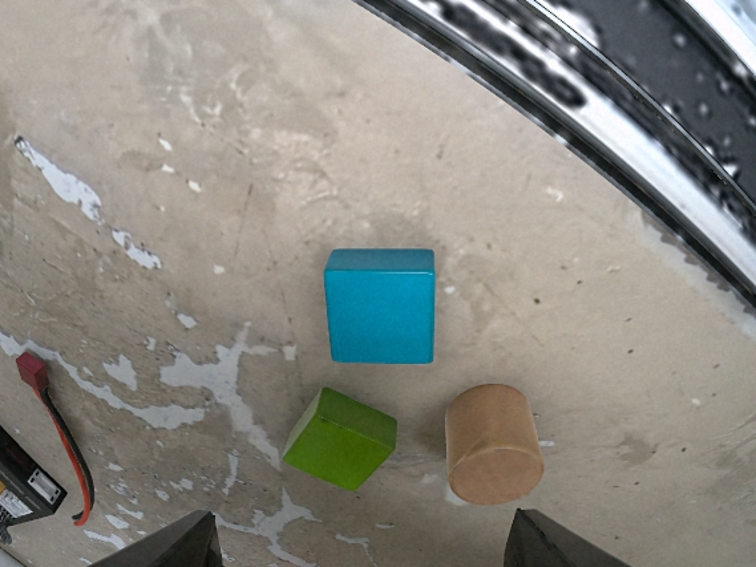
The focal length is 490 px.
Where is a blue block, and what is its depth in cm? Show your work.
Position in the image: (387, 331)
Opposite edges: (379, 248), (379, 363)
Span in pixels = 363 − 248 = 115 px
Real span ≈ 3.3 cm
Distance from the camera = focal length × real span ÷ span in pixels = 490 × 3.3 ÷ 115 = 14.1 cm
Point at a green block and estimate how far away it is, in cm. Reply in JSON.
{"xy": [347, 430], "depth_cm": 14.4}
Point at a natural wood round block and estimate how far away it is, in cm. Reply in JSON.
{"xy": [494, 445], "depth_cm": 12.5}
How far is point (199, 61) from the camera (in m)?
0.12
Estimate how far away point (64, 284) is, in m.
0.15
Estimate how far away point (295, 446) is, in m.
0.15
